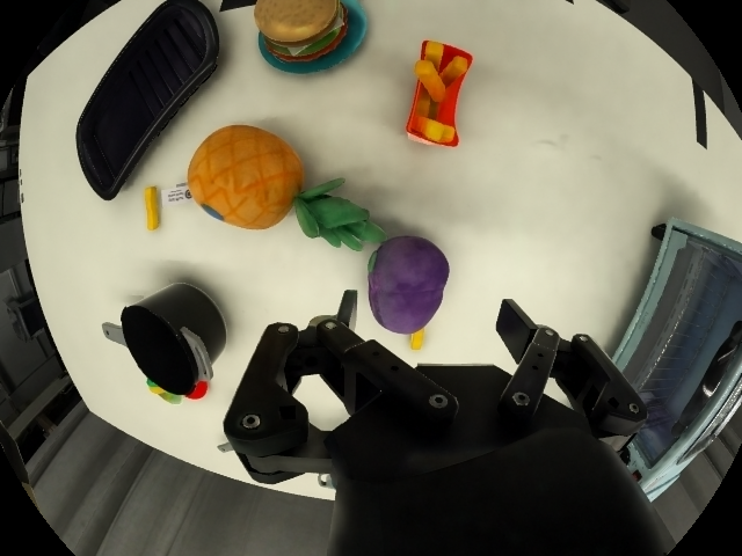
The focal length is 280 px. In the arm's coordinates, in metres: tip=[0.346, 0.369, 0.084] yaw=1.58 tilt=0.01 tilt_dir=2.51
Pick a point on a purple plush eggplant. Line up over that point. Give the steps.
Purple plush eggplant: pixel (417, 285)
Where the gripper would land: (418, 275)
Error right in the picture: about 0.001 m
Error up in the picture: about -0.007 m
Picture right, in the arm's axes = (cos(yaw), sin(yaw)) = (cos(1.58), sin(1.58)) = (-0.009, 1.000)
Picture up, in the arm's axes = (-sin(yaw), cos(yaw)) = (-1.000, -0.009)
Move = error right * picture right + error up * picture up = 0.001 * (-0.009, 1.000) + (-0.007) * (-1.000, -0.009) = (0.007, 0.001) m
Goal = tip + move = (0.346, 0.369) + (0.007, 0.001) = (0.353, 0.370) m
Length of the move = sqrt(0.007^2 + 0.001^2) = 0.007 m
Already lined up (within 0.02 m)? 0.007 < 0.02, so yes
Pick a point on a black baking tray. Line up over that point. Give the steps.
Black baking tray: pixel (147, 83)
Where the gripper would land: (418, 275)
Error right in the picture: about -0.312 m
Error up in the picture: about 0.199 m
Picture right, in the arm's axes = (cos(yaw), sin(yaw)) = (cos(1.58), sin(1.58)) = (-0.009, 1.000)
Picture up, in the arm's axes = (-sin(yaw), cos(yaw)) = (-1.000, -0.009)
Move = error right * picture right + error up * picture up = -0.312 * (-0.009, 1.000) + 0.199 * (-1.000, -0.009) = (-0.196, -0.314) m
Goal = tip + move = (0.346, 0.369) + (-0.196, -0.314) = (0.150, 0.055) m
Length of the move = sqrt((-0.196)^2 + (-0.314)^2) = 0.370 m
Already lined up (within 0.02 m)? 0.370 >= 0.02, so no
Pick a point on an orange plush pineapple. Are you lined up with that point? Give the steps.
Orange plush pineapple: pixel (223, 169)
Where the gripper would land: (418, 275)
Error right in the picture: about -0.139 m
Error up in the picture: about 0.077 m
Picture right, in the arm's axes = (cos(yaw), sin(yaw)) = (cos(1.58), sin(1.58)) = (-0.009, 1.000)
Picture up, in the arm's axes = (-sin(yaw), cos(yaw)) = (-1.000, -0.009)
Move = error right * picture right + error up * picture up = -0.139 * (-0.009, 1.000) + 0.077 * (-1.000, -0.009) = (-0.076, -0.140) m
Goal = tip + move = (0.346, 0.369) + (-0.076, -0.140) = (0.270, 0.229) m
Length of the move = sqrt((-0.076)^2 + (-0.140)^2) = 0.159 m
Lined up (within 0.02 m)? 0.159 >= 0.02, so no
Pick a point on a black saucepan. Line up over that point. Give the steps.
Black saucepan: pixel (173, 350)
Where the gripper would land: (418, 275)
Error right in the picture: about -0.290 m
Error up in the picture: about -0.138 m
Picture right, in the arm's axes = (cos(yaw), sin(yaw)) = (cos(1.58), sin(1.58)) = (-0.009, 1.000)
Picture up, in the arm's axes = (-sin(yaw), cos(yaw)) = (-1.000, -0.009)
Move = error right * picture right + error up * picture up = -0.290 * (-0.009, 1.000) + (-0.138) * (-1.000, -0.009) = (0.141, -0.289) m
Goal = tip + move = (0.346, 0.369) + (0.141, -0.289) = (0.487, 0.080) m
Length of the move = sqrt(0.141^2 + (-0.289)^2) = 0.322 m
Already lined up (within 0.02 m)? 0.322 >= 0.02, so no
